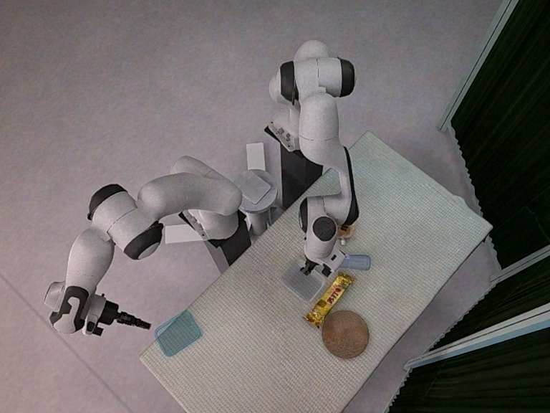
the brown round coaster seen at 354,330 to the translucent plastic bottle seen at 352,264 straight line (feet): 0.8
depth at the translucent plastic bottle seen at 352,264 (feet): 5.6
the yellow snack package seen at 331,293 distance from the clear plastic container seen at 308,291 (feet): 0.3
distance from camera to the translucent blue rounded rectangle seen at 187,333 (feet): 5.5
the clear plastic container seen at 308,291 observed depth (feet): 5.6
the surface at 387,275 rearward offset from the surface at 188,163 (feet): 0.8
spatial distance the surface at 188,163 to the surface at 364,91 (feet): 5.7
